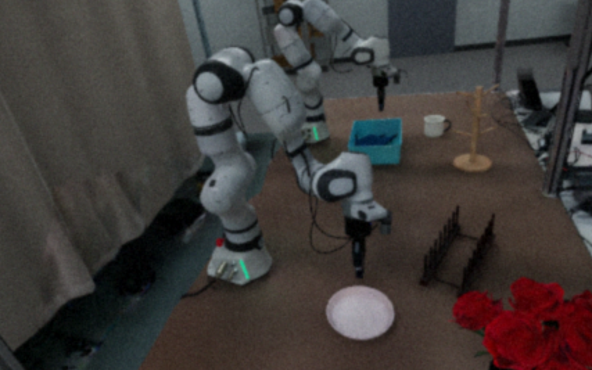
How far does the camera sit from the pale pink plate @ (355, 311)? 111cm
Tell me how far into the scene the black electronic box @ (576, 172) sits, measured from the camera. 150cm
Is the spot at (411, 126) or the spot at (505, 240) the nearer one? the spot at (505, 240)
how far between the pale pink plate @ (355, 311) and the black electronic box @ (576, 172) 103cm
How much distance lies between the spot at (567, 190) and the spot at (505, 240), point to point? 37cm
